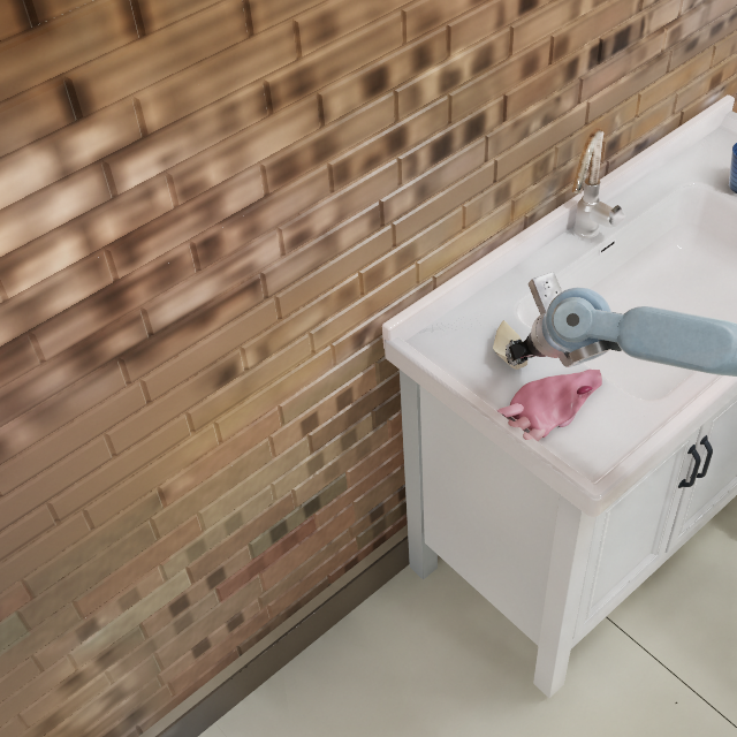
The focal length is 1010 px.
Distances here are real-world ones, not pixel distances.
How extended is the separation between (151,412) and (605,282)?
3.300 ft

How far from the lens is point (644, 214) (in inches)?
80.60

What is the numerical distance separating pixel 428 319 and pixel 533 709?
90.4 cm

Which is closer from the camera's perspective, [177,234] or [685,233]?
[177,234]

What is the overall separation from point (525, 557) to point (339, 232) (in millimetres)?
745

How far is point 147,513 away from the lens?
1.649 metres

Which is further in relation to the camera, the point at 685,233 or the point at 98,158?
the point at 685,233

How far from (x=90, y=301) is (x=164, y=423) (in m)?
0.294

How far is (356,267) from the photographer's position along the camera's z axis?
1671 millimetres

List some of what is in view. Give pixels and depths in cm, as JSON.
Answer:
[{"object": "pink glove", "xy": [564, 397], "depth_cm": 169.1}]

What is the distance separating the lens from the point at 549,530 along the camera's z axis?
178.0cm

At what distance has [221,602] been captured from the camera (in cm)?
196.5

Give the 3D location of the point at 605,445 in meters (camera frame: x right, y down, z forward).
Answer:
(0.388, 0.126, 1.649)

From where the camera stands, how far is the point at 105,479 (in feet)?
5.026

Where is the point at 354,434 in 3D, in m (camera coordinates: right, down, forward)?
(-0.028, 0.129, 1.956)

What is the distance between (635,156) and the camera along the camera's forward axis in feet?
6.943

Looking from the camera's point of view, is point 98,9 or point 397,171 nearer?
point 98,9

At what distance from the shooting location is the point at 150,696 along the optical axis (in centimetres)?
197.7
